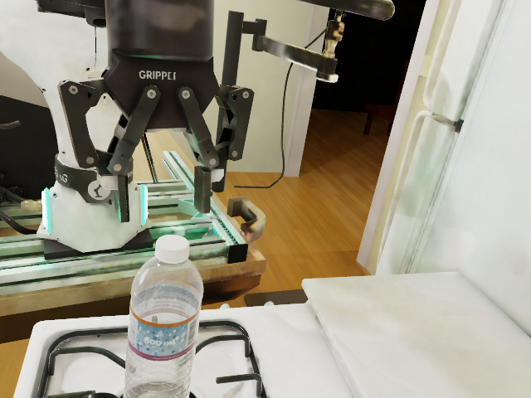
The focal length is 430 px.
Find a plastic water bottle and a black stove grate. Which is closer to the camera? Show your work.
Plastic water bottle: pixel (150, 347), depth ≈ 36.8 cm
Black stove grate: pixel (46, 370), depth ≈ 45.4 cm
Comparison: 36.8 < 45.4
Closer: plastic water bottle
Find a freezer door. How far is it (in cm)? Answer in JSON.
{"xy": [465, 51], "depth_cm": 69.4}
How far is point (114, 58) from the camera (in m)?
0.287
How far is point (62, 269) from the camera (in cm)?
66.8
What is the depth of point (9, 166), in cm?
81.0
